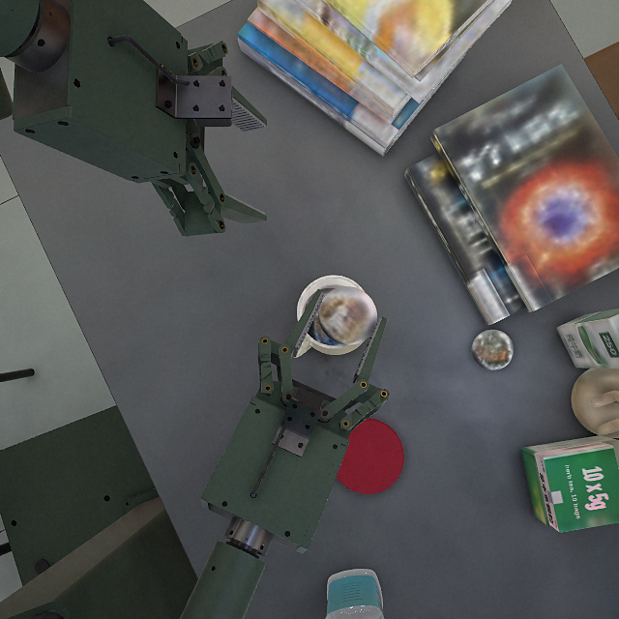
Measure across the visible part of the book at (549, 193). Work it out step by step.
Physical span ≈ 23.6 cm
Edge pixels: (496, 97), (597, 278)
Span in the image = √((597 − 496)² + (278 − 97)²) = 207 px
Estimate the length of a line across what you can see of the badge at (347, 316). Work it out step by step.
Physical span ≈ 5.9 cm
Edge pixels: (337, 342), (358, 289)
Span in the image = √((358 − 337)² + (342 − 289)²) = 57 px
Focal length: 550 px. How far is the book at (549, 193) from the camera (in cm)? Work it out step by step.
Distance from the camera = focal length × physical span ÷ span in the image = 550 × 23.6 ÷ 207 = 62.7 cm
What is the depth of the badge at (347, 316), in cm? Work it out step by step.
Distance from the camera = focal length × physical span ÷ span in the image = 550 × 5.9 ÷ 57 = 56.9 cm
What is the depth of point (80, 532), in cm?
108.7
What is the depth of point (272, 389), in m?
0.485
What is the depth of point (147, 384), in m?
0.686
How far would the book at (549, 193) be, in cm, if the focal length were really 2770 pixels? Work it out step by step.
Distance from the camera = focal length × physical span ÷ span in the image = 2770 × 23.6 ÷ 207 = 315.8 cm
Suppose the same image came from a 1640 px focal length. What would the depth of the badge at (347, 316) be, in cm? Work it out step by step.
Distance from the camera = focal length × physical span ÷ span in the image = 1640 × 5.9 ÷ 57 = 169.8 cm
